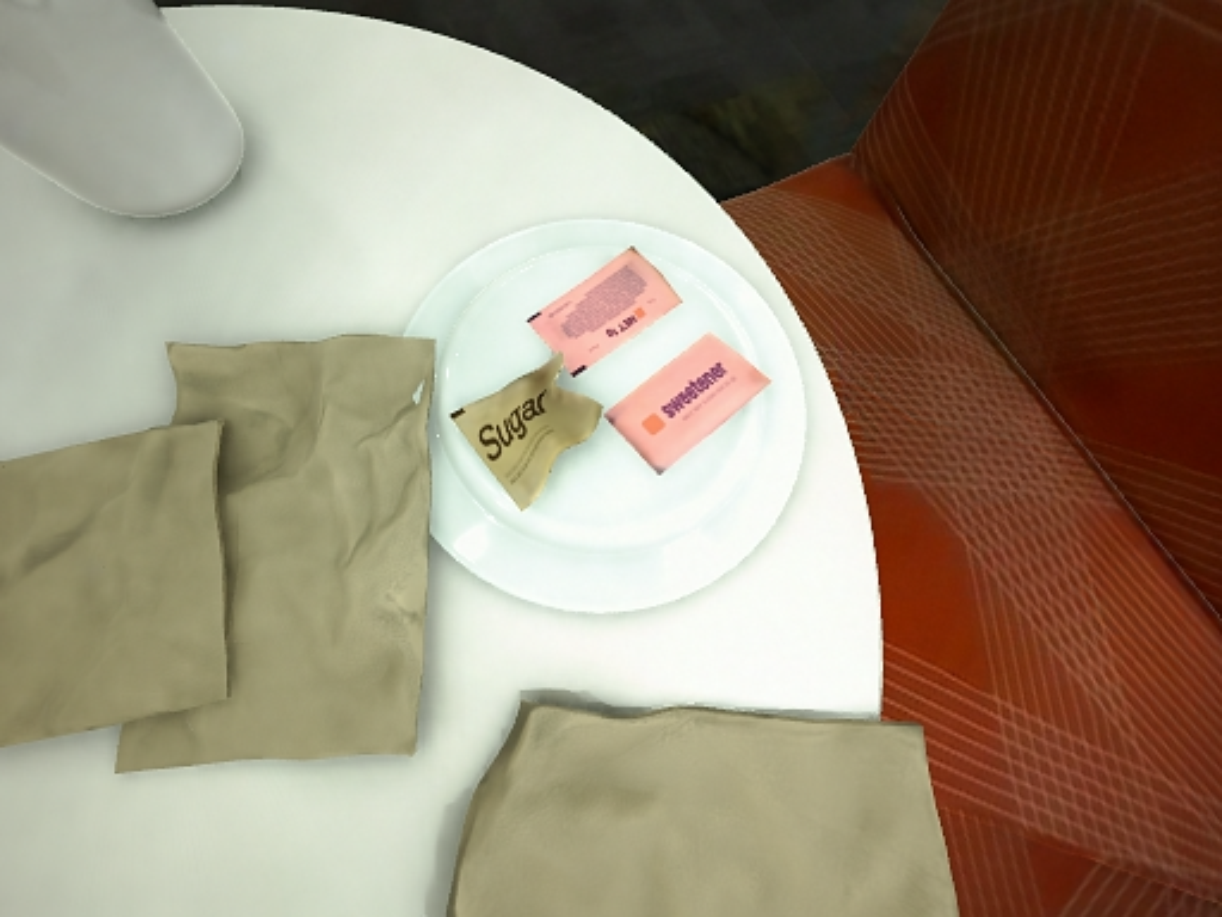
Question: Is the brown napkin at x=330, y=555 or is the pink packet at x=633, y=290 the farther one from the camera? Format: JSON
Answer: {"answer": "pink packet"}

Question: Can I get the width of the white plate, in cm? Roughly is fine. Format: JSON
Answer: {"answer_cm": 17}

